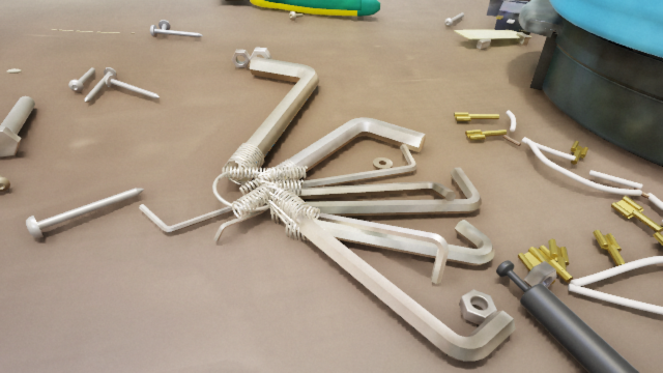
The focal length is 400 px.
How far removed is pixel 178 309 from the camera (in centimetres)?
12.0

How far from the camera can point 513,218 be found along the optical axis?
0.158 meters

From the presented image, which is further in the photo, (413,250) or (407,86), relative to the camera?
(407,86)

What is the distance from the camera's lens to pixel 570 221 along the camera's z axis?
157 millimetres

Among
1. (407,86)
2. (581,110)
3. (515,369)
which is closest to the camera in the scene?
(515,369)

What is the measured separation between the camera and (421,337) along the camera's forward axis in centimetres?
11.5

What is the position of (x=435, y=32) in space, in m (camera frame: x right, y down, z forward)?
(0.090, -0.133, 0.346)

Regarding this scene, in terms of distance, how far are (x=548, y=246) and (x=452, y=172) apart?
48mm

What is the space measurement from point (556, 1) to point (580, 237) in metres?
0.139

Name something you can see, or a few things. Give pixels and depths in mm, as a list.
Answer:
- dark grey cylinder (605, 359): 102 mm
- hex key (410, 137): 191 mm
- white wire harness (540, 255): 137 mm
- screw (34, 225): 135 mm

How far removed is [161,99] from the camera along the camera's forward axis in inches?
8.96

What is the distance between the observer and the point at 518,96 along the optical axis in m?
0.246

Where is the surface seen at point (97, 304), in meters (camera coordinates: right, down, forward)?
(-0.070, 0.035, 0.120)

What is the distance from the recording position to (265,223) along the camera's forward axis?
0.498 feet

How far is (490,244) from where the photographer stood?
5.44 inches

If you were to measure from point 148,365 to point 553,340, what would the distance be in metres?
0.113

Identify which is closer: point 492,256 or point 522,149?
point 492,256
